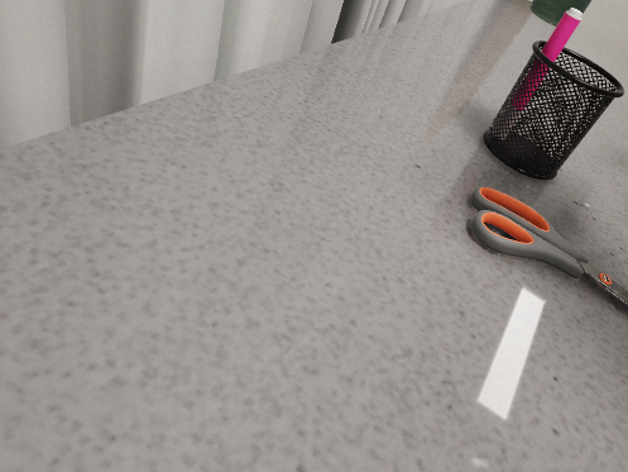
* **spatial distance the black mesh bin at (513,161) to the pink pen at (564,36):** 117 mm
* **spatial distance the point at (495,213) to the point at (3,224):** 321 mm
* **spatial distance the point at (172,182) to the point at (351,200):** 123 mm
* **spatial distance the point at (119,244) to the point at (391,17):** 631 mm
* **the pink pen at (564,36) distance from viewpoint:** 466 mm
